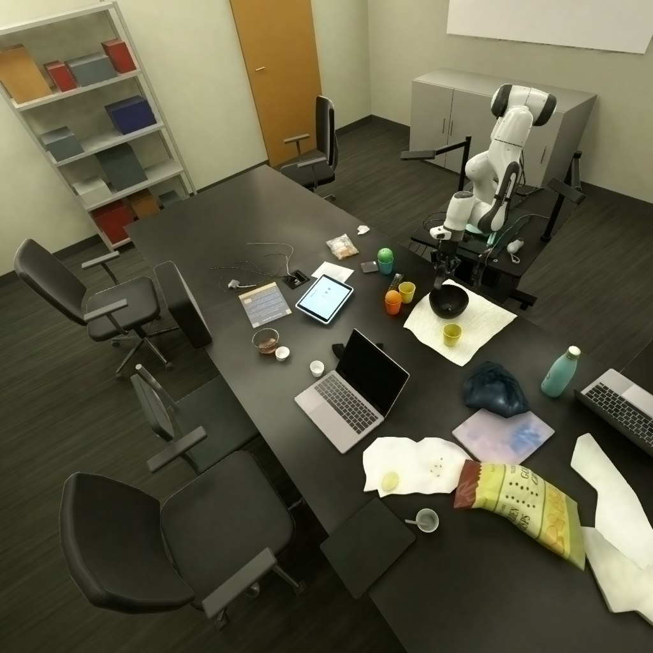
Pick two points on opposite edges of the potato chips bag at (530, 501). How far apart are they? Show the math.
Physical size ≈ 16.2 cm
Edges: (518, 527), (542, 479)
Apparent size = sqrt((542 - 518)^2 + (527 - 479)^2) = 54 px
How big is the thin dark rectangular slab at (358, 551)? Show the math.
Physical size ≈ 24.1 cm
Edges: (337, 573), (395, 515)
Apparent size = sqrt((395 - 337)^2 + (573 - 515)^2) = 82 px
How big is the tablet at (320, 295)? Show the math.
Physical size ≈ 18.9 cm
Edges: (310, 287), (339, 309)
Apparent size = sqrt((339 - 310)^2 + (309 - 287)^2) = 36 px
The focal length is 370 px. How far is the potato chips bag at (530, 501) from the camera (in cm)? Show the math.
Distance from the camera = focal length * physical size / apparent size = 370 * 16.2 / 54 = 111.0 cm
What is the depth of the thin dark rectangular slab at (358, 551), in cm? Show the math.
Distance from the camera = focal length * physical size / apparent size = 370 * 24.1 / 82 = 108.7 cm
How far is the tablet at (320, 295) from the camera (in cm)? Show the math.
Distance from the camera = focal length * physical size / apparent size = 370 * 18.9 / 36 = 194.2 cm
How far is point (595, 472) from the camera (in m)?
1.18
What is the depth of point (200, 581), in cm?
135.1
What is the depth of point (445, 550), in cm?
109.9
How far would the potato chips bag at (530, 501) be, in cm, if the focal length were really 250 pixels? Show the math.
Distance from the camera = focal length * physical size / apparent size = 250 * 16.2 / 54 = 75.0 cm
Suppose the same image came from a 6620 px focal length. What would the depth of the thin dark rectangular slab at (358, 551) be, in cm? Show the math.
Distance from the camera = focal length * physical size / apparent size = 6620 * 24.1 / 82 = 1945.6 cm
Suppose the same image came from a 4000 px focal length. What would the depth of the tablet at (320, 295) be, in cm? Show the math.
Distance from the camera = focal length * physical size / apparent size = 4000 * 18.9 / 36 = 2100.0 cm
